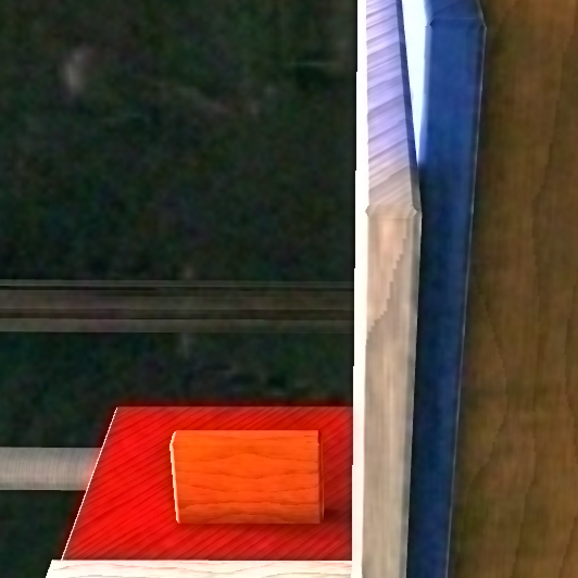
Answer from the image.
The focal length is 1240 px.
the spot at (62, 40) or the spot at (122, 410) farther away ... The spot at (62, 40)
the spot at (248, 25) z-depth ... 56.5 centimeters
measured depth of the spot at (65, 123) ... 58.8 centimeters
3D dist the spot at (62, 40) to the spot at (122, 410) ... 18.3 centimeters
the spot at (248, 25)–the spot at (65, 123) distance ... 9.8 centimeters
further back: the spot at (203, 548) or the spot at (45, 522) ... The spot at (45, 522)
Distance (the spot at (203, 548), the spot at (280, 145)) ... 23.8 centimeters
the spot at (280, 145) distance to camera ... 58.7 centimeters
